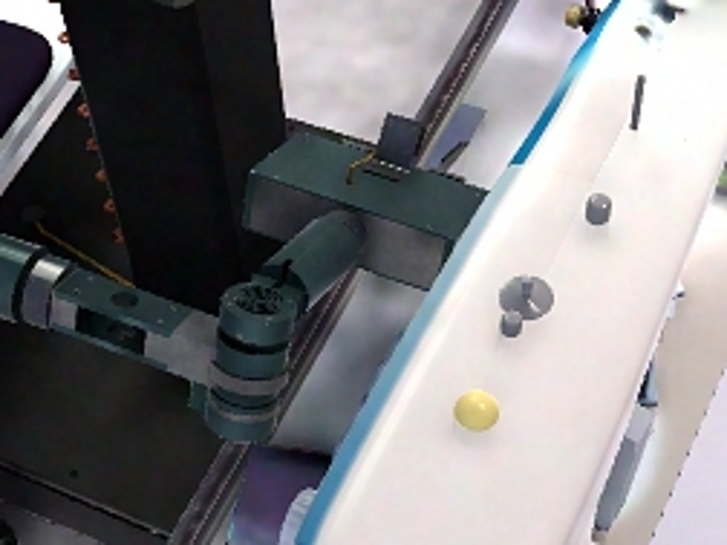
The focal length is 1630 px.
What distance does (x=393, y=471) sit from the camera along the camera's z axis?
2.861 feet

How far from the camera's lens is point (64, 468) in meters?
1.695

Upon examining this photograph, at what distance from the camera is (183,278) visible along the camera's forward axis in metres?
1.661

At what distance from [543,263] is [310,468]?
0.257m

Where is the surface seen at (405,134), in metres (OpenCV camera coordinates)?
(0.027, -0.095, 1.150)

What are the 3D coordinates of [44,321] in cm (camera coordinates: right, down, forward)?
(-20.4, 3.1, 103.6)

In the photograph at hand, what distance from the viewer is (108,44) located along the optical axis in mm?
1403

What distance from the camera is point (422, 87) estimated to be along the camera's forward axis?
92.38 inches

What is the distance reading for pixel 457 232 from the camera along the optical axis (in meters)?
1.086

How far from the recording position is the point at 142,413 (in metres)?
1.732

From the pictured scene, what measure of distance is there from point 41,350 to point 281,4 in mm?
861

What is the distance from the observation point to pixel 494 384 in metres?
0.902

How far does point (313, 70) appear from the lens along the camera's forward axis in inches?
93.61

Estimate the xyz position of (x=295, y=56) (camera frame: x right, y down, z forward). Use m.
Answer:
(-0.100, -0.313, 2.396)
